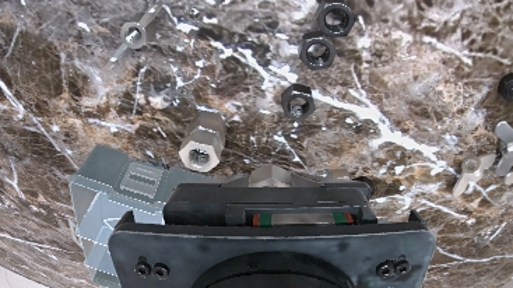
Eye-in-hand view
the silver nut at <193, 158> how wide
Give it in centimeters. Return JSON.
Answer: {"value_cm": 2.5}
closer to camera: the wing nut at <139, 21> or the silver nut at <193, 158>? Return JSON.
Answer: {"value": "wing nut"}
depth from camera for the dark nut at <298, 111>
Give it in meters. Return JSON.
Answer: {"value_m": 0.204}
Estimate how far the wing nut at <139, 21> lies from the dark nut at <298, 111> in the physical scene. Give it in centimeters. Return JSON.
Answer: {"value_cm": 11.6}
